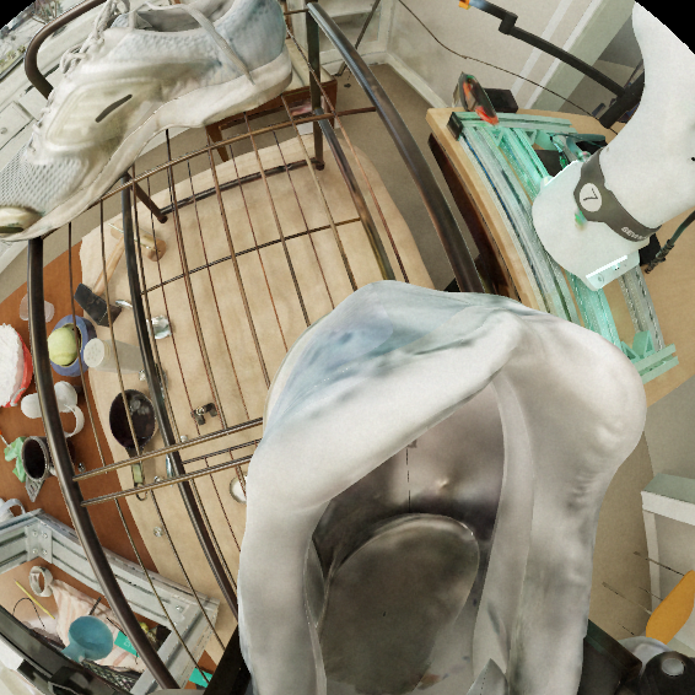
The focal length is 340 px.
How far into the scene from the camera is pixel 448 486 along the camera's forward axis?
0.332 feet

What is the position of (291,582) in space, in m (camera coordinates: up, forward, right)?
(-0.036, 0.043, -0.009)

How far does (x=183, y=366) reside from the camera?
485 mm

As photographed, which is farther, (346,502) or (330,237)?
(330,237)

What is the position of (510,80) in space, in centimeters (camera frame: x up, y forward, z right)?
(112.8, 101.2, 66.4)

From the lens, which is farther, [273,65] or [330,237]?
[330,237]

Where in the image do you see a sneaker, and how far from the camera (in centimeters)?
[473, 538], 8.8 centimeters

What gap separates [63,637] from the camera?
13.46 inches

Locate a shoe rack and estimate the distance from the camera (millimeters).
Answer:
(76, 502), 156 millimeters

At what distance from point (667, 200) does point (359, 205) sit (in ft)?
1.136

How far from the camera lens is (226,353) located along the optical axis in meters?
0.491

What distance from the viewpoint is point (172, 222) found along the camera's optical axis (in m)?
0.523

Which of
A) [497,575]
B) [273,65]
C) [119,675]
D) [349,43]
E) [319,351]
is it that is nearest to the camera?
[319,351]

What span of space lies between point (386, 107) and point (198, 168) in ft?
5.172

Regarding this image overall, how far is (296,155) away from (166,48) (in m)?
0.464

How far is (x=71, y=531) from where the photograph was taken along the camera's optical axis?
1.372ft

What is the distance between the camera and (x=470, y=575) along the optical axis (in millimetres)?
90

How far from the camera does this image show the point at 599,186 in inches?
11.16

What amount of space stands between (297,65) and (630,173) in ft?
4.112
